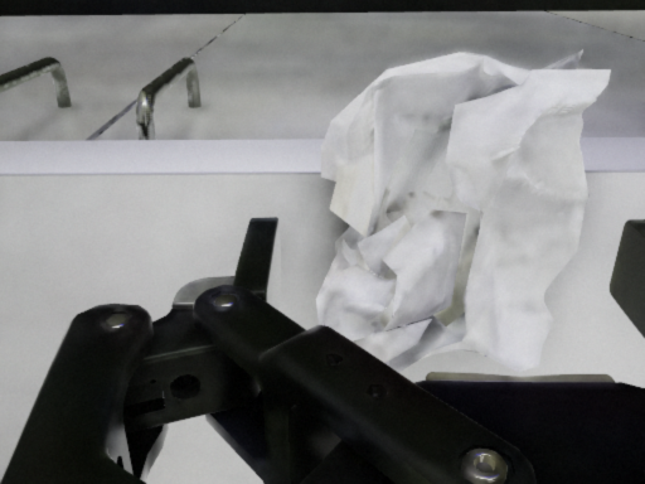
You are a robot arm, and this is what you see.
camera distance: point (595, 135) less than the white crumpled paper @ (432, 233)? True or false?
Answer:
False.
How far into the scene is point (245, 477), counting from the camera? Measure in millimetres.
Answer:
244 millimetres.
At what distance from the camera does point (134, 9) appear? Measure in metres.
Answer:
0.984 metres.
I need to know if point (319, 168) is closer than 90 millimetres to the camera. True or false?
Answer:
False.
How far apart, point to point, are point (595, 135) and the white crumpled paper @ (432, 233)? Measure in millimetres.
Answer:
199 millimetres.
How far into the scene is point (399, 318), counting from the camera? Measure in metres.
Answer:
0.159 metres.
